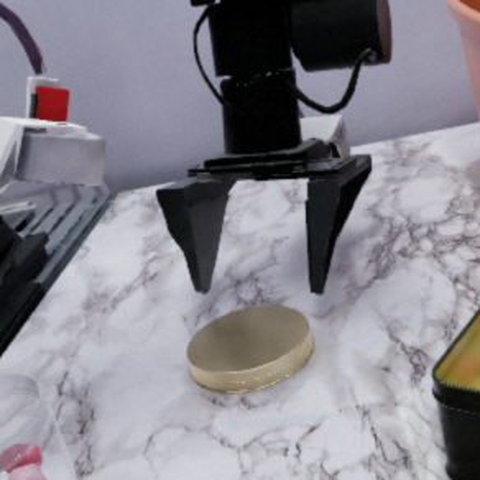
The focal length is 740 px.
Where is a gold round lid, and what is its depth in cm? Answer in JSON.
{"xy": [267, 352], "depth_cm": 46.2}
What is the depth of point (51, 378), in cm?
52.1
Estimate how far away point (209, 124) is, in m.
0.93
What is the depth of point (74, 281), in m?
0.68
